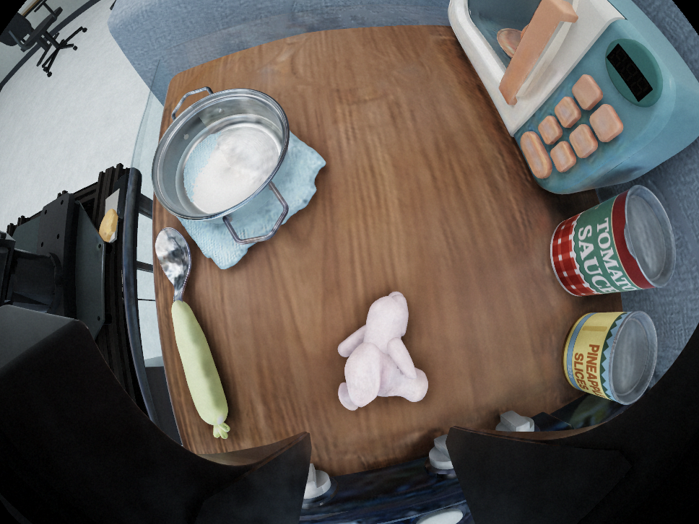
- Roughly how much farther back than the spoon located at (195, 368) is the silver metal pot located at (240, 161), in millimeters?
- 33 millimetres
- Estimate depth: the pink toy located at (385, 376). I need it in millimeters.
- 152 millimetres
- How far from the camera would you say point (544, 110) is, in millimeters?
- 150 millimetres
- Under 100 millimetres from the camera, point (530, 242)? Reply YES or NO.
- NO
